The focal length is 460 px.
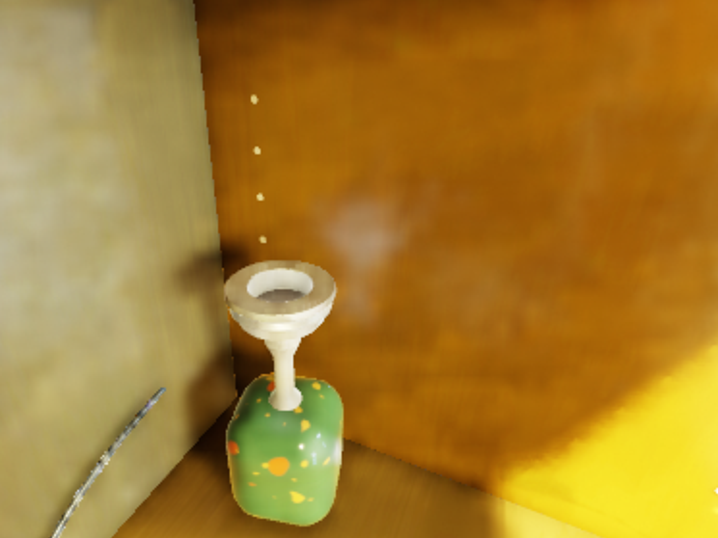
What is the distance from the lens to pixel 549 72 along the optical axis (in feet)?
0.720

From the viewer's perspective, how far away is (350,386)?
0.354m

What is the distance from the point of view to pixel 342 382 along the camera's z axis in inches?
13.99

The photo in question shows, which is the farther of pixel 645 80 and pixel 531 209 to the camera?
pixel 531 209

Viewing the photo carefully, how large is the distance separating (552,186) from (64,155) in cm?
24.0

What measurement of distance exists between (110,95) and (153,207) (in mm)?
68

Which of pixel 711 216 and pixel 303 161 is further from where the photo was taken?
pixel 303 161

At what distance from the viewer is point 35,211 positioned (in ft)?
0.652

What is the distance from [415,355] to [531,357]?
7.2 centimetres

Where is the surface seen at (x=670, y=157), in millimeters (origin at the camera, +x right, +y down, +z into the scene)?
(137, -50, 218)

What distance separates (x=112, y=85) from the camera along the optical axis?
0.224 metres

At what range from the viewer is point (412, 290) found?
297 mm

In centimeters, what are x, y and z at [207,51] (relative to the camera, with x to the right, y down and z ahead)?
(-9.5, -13.6, 27.6)

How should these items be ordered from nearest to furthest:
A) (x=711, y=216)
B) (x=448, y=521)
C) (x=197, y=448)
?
(x=711, y=216) < (x=448, y=521) < (x=197, y=448)

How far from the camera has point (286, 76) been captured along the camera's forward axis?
0.868 ft

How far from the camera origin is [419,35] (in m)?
0.231

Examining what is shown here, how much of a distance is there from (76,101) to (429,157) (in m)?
0.182

